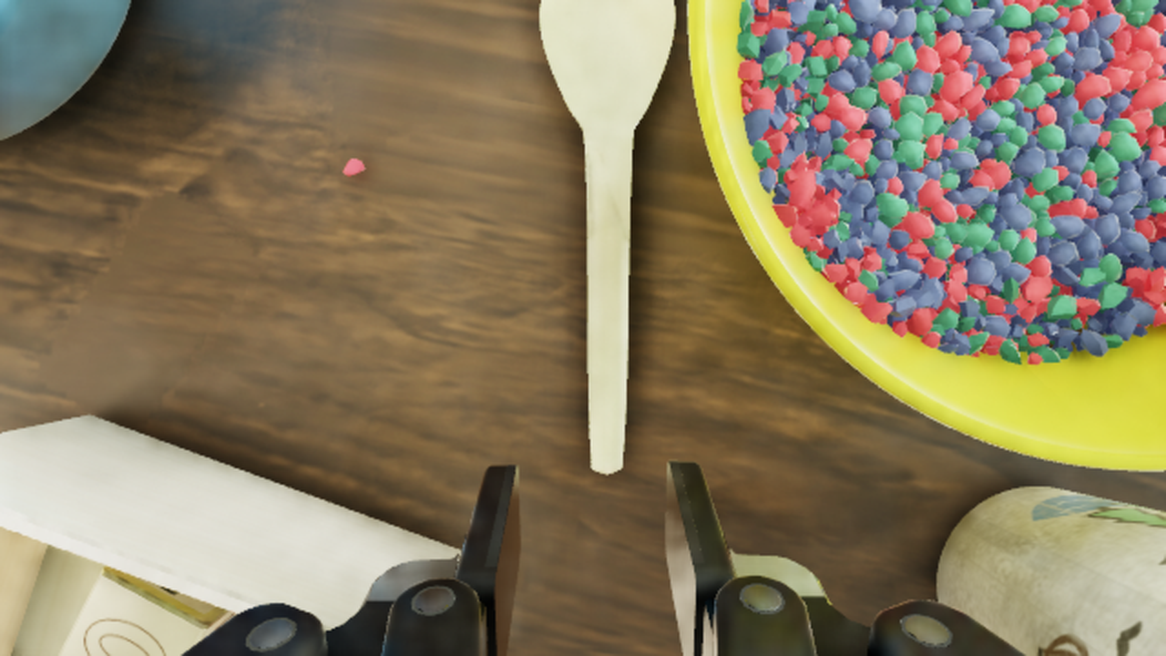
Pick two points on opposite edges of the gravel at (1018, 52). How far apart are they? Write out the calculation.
True size ≈ 1.5 cm
Opposite edges: (991, 28), (1034, 67)
Size in the image = sqrt((1034 - 991)^2 + (67 - 28)^2) = 58 px
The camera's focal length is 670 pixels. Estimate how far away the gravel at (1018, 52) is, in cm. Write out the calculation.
Depth = focal length * true size / size in the image = 670 * 1.5 / 58 = 17.3 cm
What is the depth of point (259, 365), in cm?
20.0
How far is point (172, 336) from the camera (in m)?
0.201
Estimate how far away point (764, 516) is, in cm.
19.8
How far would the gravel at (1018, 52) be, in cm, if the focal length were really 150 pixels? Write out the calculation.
Depth = focal length * true size / size in the image = 150 * 1.5 / 58 = 3.9 cm
